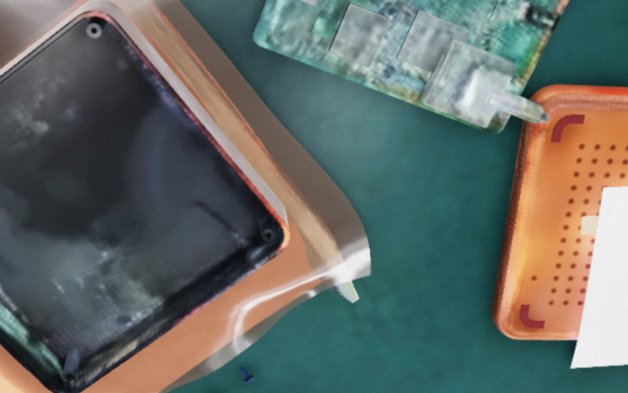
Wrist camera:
Q: What depth does the camera see the spot at pixel [538, 281] at?
[A] 0.882 m
[B] 0.218 m
[C] 0.438 m
[D] 1.774 m
A: C
Q: Work out which of the spot at pixel [178, 130] and the spot at pixel [422, 377] is closer to the camera.
[A] the spot at pixel [422, 377]
[B] the spot at pixel [178, 130]
A: B
Q: How far does the spot at pixel [473, 279] lie from the point of view of this shot?
[A] 2.669 m
[B] 0.813 m
[C] 1.473 m
[D] 0.449 m
A: D
Q: For this image, determine the depth of the spot at pixel [373, 58].
[A] 0.232 m
[B] 0.392 m
A: B
Q: What's the camera's distance to the spot at pixel [475, 201]?
[A] 0.112 m
[B] 0.220 m
[C] 0.432 m
A: C
